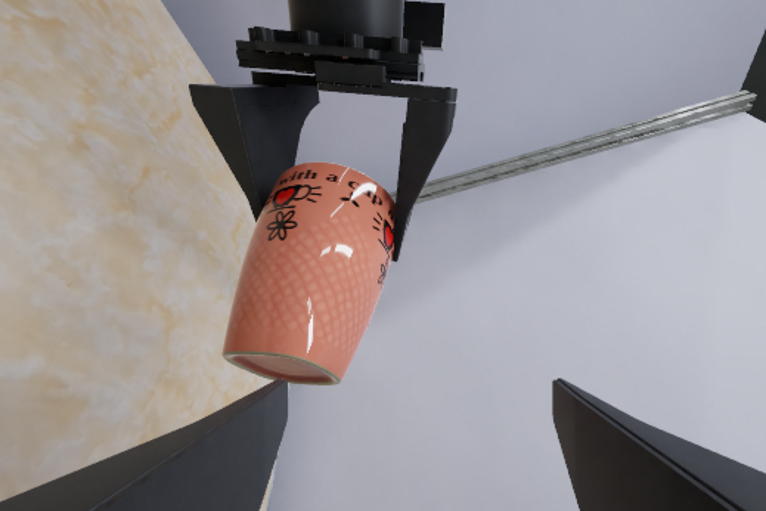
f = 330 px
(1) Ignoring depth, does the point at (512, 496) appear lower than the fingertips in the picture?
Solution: Yes.
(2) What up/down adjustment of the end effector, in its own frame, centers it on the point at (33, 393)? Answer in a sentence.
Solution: The gripper should go 4.5 centimetres down.
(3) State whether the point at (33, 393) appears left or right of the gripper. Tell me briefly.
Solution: Left, I think.
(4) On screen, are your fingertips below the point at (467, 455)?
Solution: No.
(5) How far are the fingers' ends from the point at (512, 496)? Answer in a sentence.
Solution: That's about 35.6 centimetres.
